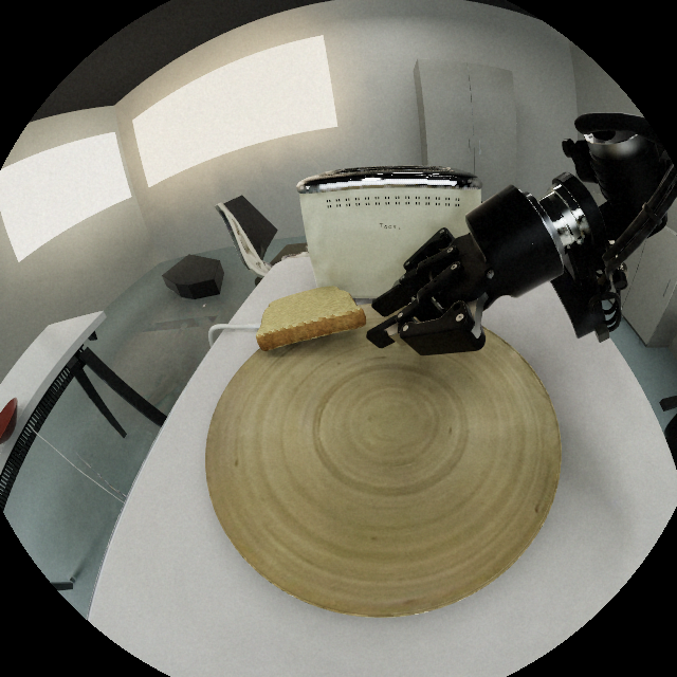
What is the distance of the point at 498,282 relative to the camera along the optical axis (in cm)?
14.5

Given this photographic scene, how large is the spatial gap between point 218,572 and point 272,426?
136 millimetres

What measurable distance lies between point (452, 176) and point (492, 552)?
1.107 feet

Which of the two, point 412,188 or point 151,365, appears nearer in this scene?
point 412,188

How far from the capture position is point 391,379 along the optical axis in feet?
0.801

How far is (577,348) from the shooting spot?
0.772 ft

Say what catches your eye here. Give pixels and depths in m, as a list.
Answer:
- bread (330, 303): 0.278 m

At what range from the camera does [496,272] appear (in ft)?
0.464

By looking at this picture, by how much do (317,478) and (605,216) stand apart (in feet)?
1.010

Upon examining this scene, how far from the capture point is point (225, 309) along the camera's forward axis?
190.7cm

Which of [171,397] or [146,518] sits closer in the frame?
[146,518]

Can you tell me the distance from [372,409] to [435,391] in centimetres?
6.0

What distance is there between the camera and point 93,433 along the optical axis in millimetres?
1053

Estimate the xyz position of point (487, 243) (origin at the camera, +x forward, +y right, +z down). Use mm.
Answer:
(138, 94, -60)

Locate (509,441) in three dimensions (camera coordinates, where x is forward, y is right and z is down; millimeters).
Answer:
(164, 135, 81)

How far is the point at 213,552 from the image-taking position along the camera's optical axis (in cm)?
13.5

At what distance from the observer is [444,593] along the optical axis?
88 millimetres

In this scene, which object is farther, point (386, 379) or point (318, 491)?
point (386, 379)
